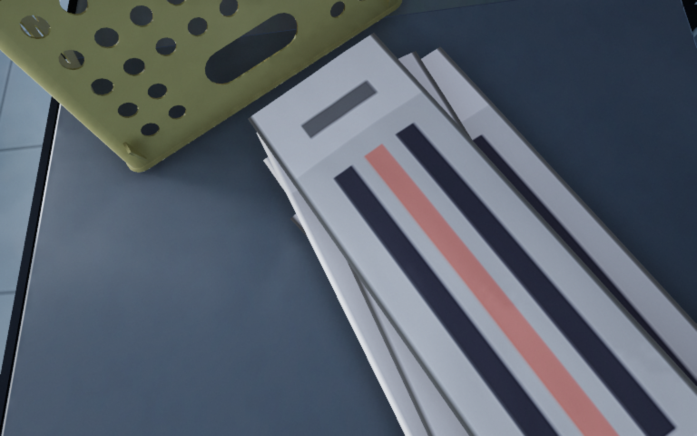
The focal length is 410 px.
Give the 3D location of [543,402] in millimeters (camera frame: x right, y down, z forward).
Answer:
(59, 56, 126)

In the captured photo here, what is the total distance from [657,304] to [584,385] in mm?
42

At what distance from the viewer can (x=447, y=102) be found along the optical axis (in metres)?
0.166

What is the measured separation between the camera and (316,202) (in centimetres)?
15.5

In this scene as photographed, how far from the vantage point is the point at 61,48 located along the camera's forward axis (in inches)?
5.71

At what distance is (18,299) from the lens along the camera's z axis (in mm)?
199

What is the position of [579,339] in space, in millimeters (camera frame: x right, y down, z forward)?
(72, 38, 129)

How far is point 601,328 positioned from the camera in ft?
0.425

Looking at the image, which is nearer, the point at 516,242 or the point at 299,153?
the point at 516,242

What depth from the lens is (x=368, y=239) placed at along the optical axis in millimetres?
147

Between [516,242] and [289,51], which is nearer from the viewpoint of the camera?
[516,242]

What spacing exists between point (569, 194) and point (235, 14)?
15.1 centimetres

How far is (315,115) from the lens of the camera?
0.165m

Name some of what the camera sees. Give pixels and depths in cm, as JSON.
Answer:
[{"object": "flat striped rectangle", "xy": [456, 283], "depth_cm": 13.8}]

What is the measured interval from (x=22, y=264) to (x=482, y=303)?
8.50 inches

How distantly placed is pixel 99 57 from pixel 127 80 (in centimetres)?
1.4

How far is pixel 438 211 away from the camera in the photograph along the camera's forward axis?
0.146m

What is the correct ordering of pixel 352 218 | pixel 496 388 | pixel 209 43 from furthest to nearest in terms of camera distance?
pixel 209 43 → pixel 352 218 → pixel 496 388
